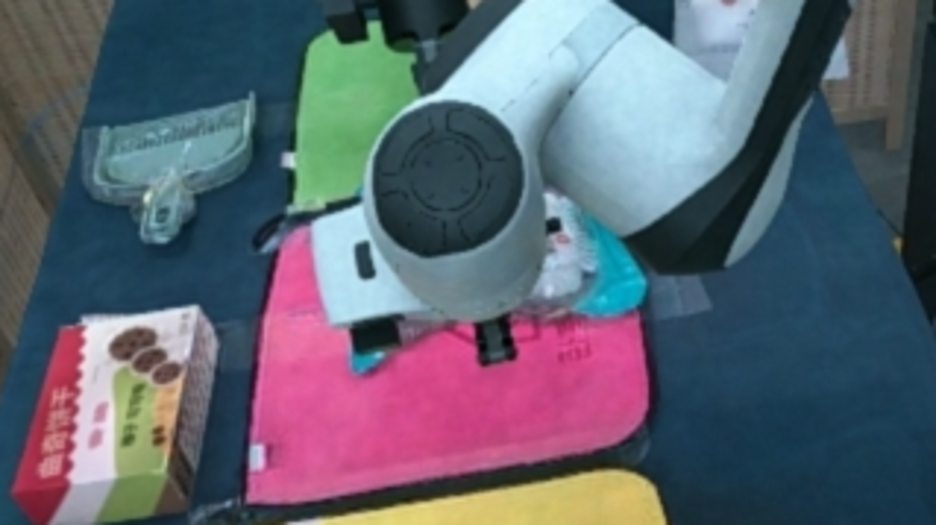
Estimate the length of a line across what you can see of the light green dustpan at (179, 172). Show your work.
Physical span: about 14.3 cm
Endpoints: (88, 193), (251, 157)
Span in the image = sqrt((251 - 88)^2 + (193 - 157)^2) = 167 px
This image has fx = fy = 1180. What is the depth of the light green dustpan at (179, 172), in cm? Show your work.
Depth = focal length * physical span / span in the image = 1180 * 14.3 / 167 = 101.0 cm
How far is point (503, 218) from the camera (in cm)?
52.5
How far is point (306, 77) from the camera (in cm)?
117.7
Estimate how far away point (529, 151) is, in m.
0.537
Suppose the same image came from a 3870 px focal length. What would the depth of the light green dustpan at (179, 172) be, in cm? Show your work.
Depth = focal length * physical span / span in the image = 3870 * 14.3 / 167 = 331.4 cm
